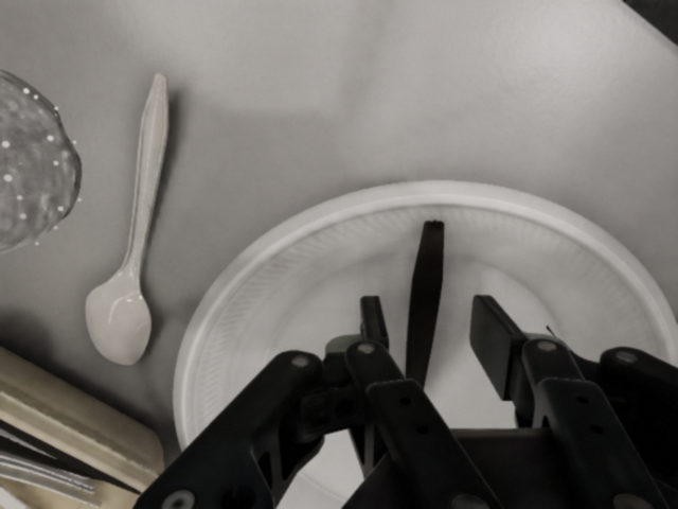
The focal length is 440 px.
nearest to cam (the black plastic fork at (426, 259)|the point at (398, 338)): the black plastic fork at (426, 259)
nearest to cam (the white plastic spoon at (122, 304)|the point at (603, 469)): the point at (603, 469)
nearest to cam (the point at (627, 457)|the point at (254, 301)): the point at (627, 457)
nearest to cam (the point at (500, 508)|the point at (261, 294)): the point at (500, 508)
Distance (the white plastic spoon at (122, 304), the point at (398, 338)): 12.7 cm
